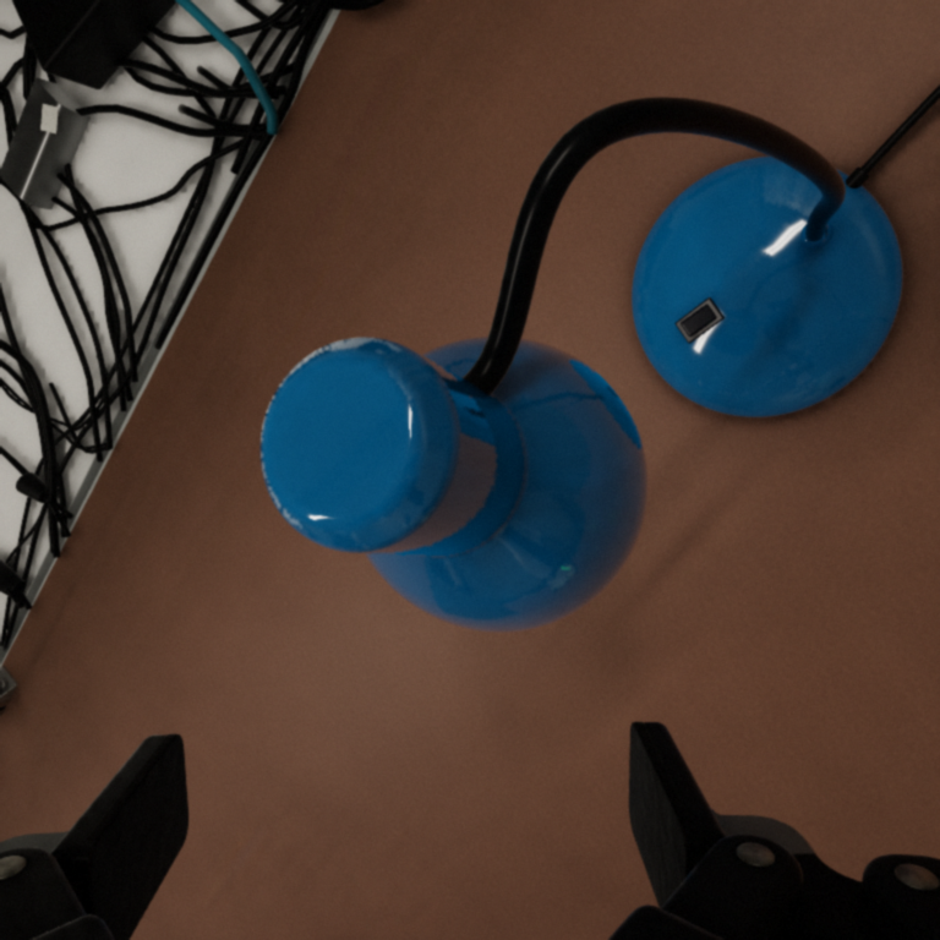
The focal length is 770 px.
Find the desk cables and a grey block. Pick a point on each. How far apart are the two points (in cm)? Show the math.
Desk cables: pixel (250, 88), depth ~ 59.6 cm
Grey block: pixel (48, 115), depth ~ 68.0 cm
Gap in the image plane ~ 20.2 cm
Depth gap = 68.0 - 59.6 = 8.4 cm
Distance = sqrt(gap in the image plane**2 + depth gap**2) = sqrt(20.2**2 + 8.4**2) = 21.9 cm
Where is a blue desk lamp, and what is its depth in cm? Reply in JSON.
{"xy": [514, 435], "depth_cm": 22.5}
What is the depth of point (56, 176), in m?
0.713
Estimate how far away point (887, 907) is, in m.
0.094
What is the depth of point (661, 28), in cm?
46.3
